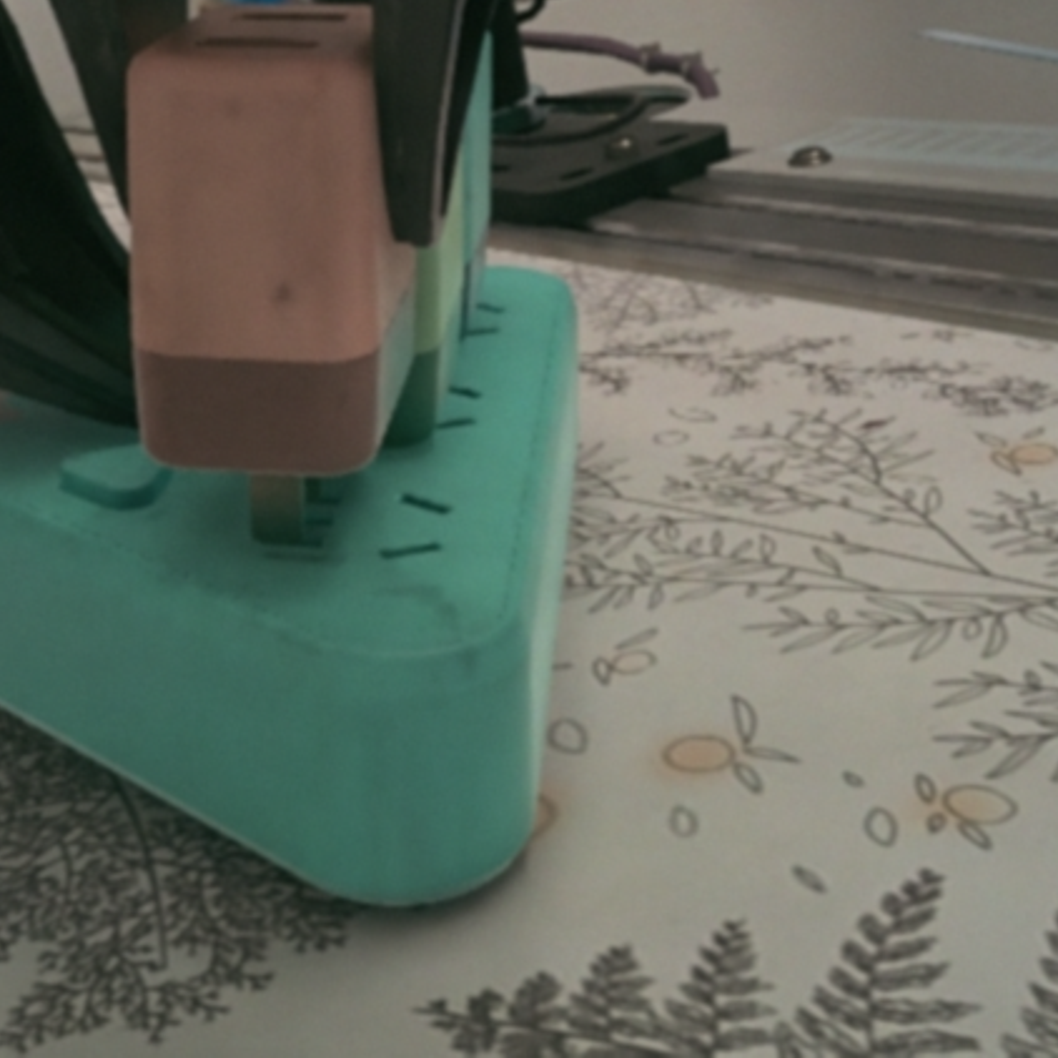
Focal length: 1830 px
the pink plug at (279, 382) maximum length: 6.3 cm.
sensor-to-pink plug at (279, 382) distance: 19.5 cm.
